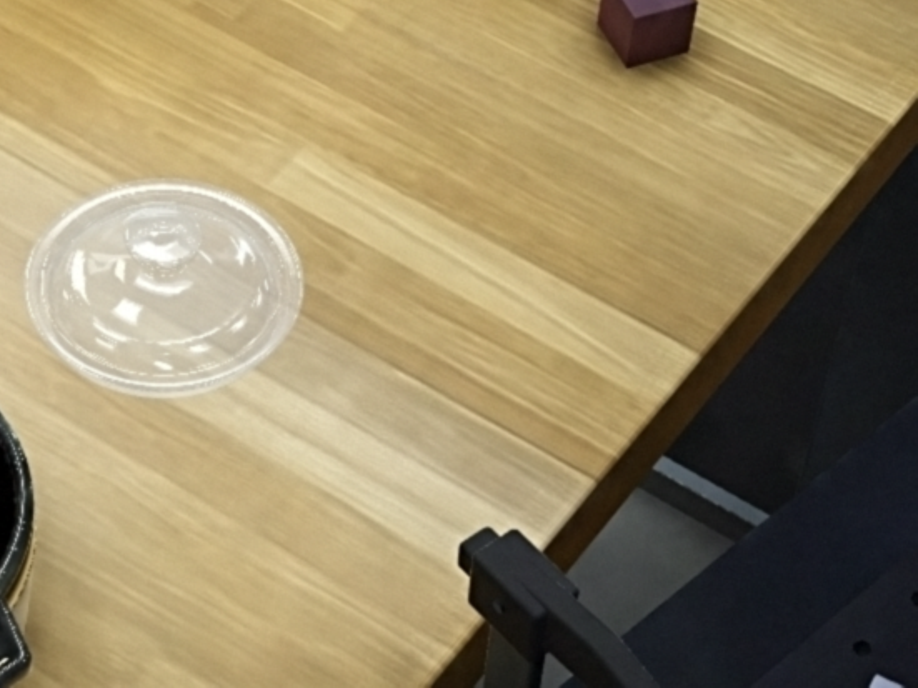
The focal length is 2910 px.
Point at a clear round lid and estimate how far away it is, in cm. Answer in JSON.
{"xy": [204, 274], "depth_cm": 96.0}
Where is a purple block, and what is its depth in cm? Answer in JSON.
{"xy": [633, 22], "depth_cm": 103.8}
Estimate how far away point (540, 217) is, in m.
1.01
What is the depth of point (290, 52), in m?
1.06
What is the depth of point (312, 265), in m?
0.99
